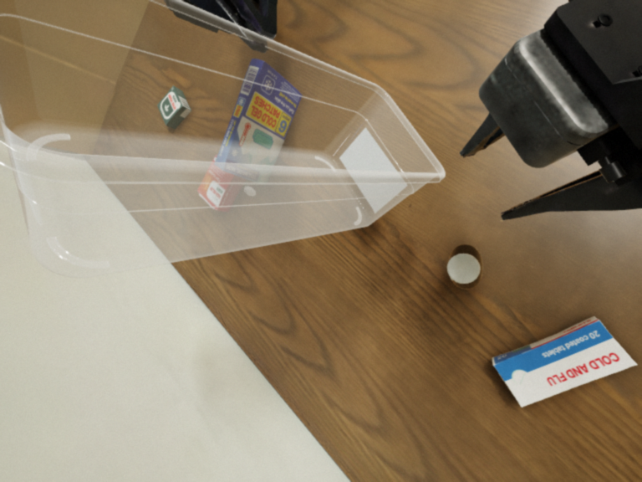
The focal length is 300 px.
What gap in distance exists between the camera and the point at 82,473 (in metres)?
0.299

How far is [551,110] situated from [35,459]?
47.2 cm

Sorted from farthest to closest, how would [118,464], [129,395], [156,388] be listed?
[156,388], [129,395], [118,464]

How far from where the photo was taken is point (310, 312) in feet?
1.654

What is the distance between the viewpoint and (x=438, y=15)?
426mm

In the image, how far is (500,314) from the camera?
37.8 cm

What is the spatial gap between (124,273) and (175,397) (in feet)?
0.901

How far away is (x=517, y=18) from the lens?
38.1cm

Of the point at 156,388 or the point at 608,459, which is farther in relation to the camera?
the point at 156,388

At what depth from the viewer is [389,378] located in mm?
439

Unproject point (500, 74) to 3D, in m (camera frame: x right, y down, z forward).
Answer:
(0.065, -0.060, 0.109)

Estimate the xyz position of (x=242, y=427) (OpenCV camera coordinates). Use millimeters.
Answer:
(-114, 271, 437)

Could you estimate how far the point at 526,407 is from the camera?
1.187 feet

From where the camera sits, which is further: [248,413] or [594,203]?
[248,413]

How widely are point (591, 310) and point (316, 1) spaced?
0.614m

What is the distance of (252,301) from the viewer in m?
0.563

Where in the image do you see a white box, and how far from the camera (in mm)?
[586, 346], 317 mm

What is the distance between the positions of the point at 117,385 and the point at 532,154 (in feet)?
1.613
